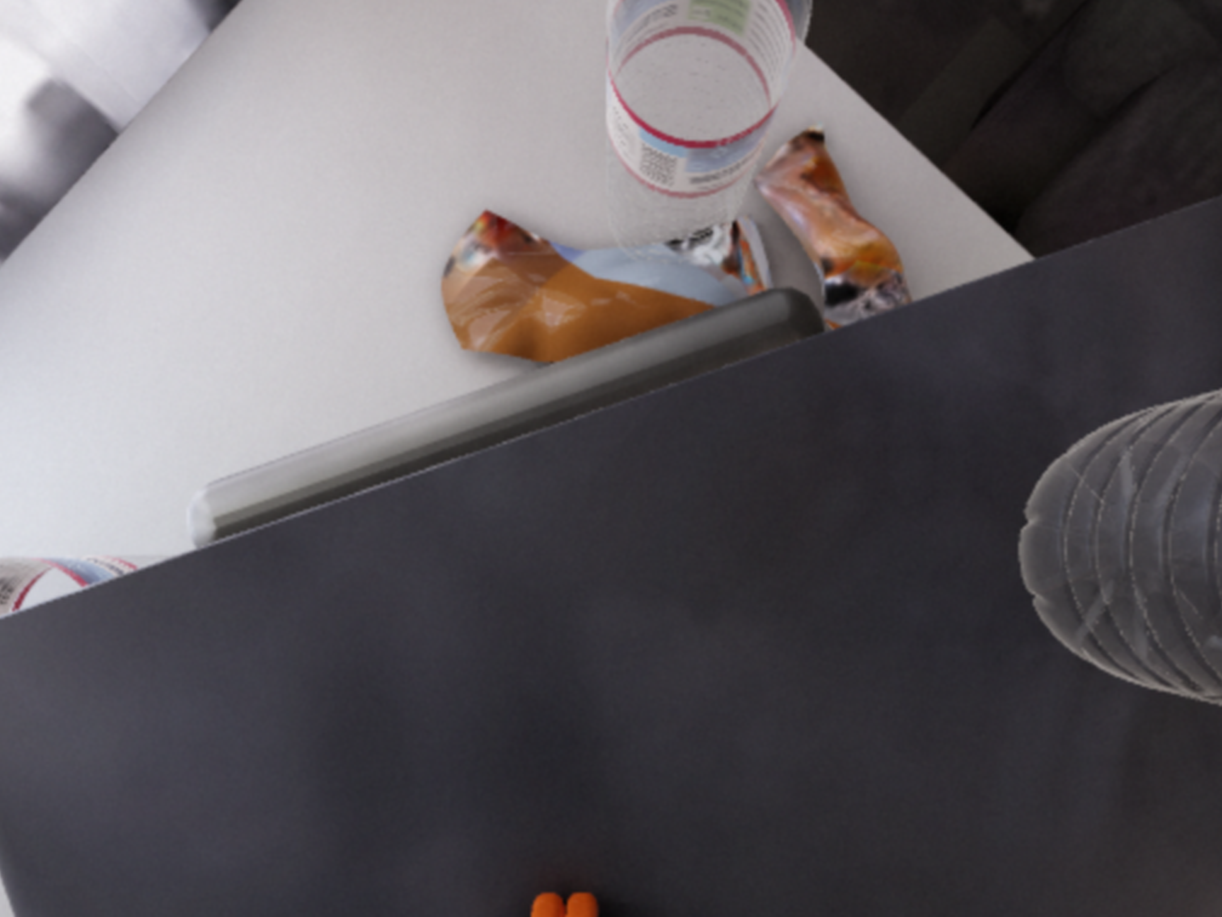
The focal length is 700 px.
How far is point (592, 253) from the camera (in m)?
0.362
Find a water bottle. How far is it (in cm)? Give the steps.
Position in the image: (716, 95)
Opposite edges: (606, 62), (782, 98)
Size in the image = sqrt((782 - 606)**2 + (98 - 62)**2) = 180 px
True size ~ 6.1 cm
Distance from the camera = focal length * true size / size in the image = 700 * 6.1 / 180 = 23.7 cm
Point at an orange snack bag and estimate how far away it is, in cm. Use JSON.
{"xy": [798, 190], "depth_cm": 34.8}
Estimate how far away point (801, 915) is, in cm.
17.2
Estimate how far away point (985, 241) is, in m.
0.372
